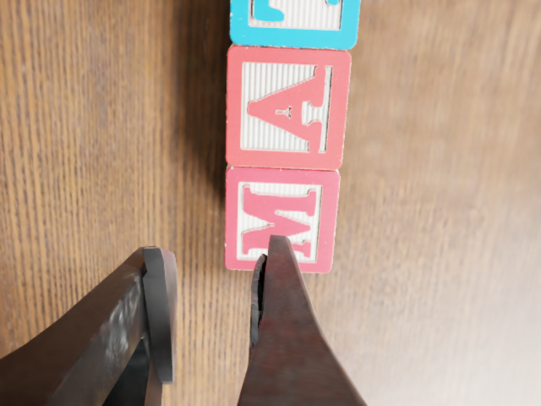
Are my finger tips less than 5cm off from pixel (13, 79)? No
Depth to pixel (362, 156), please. Approx. 17.7cm
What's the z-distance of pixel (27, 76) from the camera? Approx. 16.9cm
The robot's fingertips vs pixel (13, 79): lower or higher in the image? Lower
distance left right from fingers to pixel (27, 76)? 6.2cm to the left
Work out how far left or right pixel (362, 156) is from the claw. 3.9cm to the right
